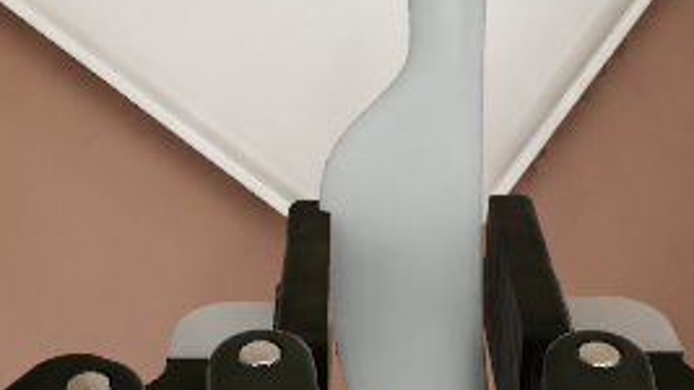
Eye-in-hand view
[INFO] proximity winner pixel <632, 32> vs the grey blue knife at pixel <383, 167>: grey blue knife at pixel <383, 167>
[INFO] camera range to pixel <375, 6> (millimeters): 327
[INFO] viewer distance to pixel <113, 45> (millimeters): 328
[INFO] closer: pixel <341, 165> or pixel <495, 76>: pixel <341, 165>
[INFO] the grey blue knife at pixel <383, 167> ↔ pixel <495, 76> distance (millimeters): 165
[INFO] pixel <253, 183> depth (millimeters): 316
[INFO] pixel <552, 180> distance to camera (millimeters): 328
